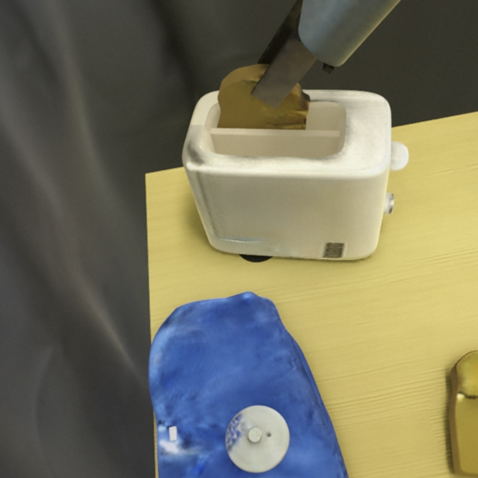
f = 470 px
**Question:** open gripper how much for the white teapot lid? In m, please. No need to be exact. Digits only.
**Answer:** 0.06

**Question:** Quick check: how far is the white toaster at (x=334, y=201) from the white teapot lid at (x=257, y=449)? In m, please. No need to be exact. Digits only.
**Answer:** 0.26

**Question:** From the camera, how far is the white teapot lid? In m, please. No need to be exact. Digits only.
**Answer:** 0.44

**Question:** Depth reading at the white toaster? In m, please. No need to be exact. Digits only.
**Answer:** 0.49

